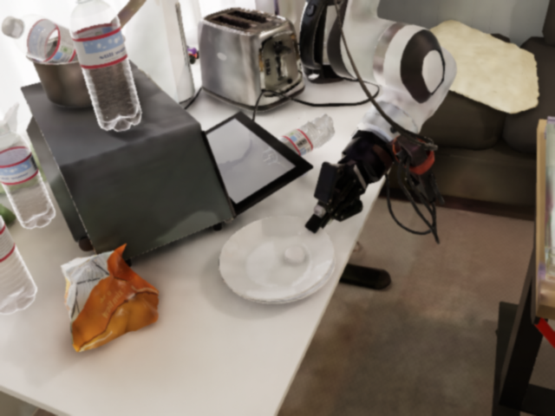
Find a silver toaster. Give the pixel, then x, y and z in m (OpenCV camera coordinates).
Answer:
(243, 47), at (-0.075, -0.351, 1.126)

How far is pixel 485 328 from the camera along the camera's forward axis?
157.6 centimetres

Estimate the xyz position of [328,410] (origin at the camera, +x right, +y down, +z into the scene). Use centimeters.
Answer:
(13.8, 55.0, 140.0)

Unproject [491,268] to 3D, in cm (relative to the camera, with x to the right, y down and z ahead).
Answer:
(73.8, 20.8, 178.1)

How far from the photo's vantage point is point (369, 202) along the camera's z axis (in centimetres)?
89.6

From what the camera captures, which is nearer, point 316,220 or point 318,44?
point 316,220

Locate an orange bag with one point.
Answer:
(93, 300)

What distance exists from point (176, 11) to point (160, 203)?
1.972 feet

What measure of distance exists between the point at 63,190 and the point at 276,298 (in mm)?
328

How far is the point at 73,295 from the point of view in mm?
658

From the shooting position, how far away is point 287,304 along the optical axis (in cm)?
72.0

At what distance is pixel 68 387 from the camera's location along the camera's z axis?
638 millimetres

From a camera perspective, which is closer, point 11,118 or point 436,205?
point 11,118

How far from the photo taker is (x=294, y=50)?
1194 mm

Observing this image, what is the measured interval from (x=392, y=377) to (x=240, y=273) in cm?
89.6

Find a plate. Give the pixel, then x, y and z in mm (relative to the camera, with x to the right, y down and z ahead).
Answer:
(241,263), at (-54, 82, 770)

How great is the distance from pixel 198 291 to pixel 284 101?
0.610 metres

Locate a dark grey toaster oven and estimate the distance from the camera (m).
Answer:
(150, 162), 0.724 m

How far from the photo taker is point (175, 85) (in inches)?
49.00

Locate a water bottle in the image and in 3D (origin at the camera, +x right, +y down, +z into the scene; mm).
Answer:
(98, 60), at (-233, -193, 672)

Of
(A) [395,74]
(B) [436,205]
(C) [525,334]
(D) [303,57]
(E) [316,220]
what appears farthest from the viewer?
(B) [436,205]

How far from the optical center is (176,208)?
30.86 inches
